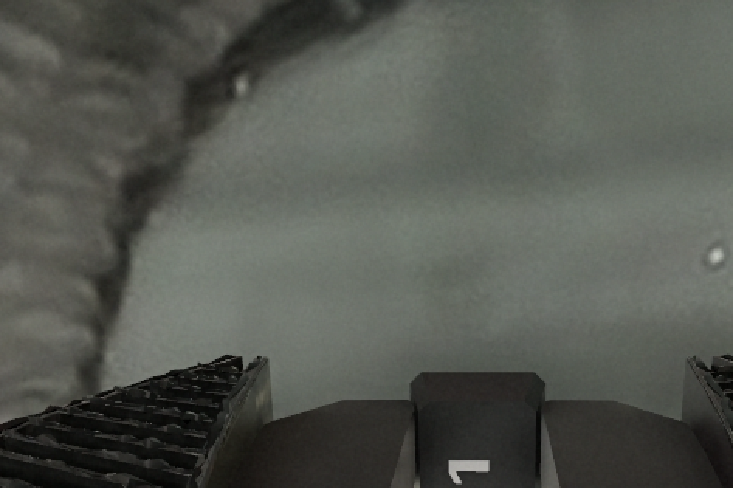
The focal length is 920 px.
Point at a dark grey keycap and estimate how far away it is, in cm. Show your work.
Position in the image: (488, 445)
Opposite edges: (415, 439), (540, 439)
Apparent span = 540 - 415 = 125 px
True span ≈ 1.5 cm
Depth = focal length · true span / apparent span = 920 · 1.5 / 125 = 11.0 cm
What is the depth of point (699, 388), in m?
0.096
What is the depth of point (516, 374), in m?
0.111
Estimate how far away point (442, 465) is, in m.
0.109
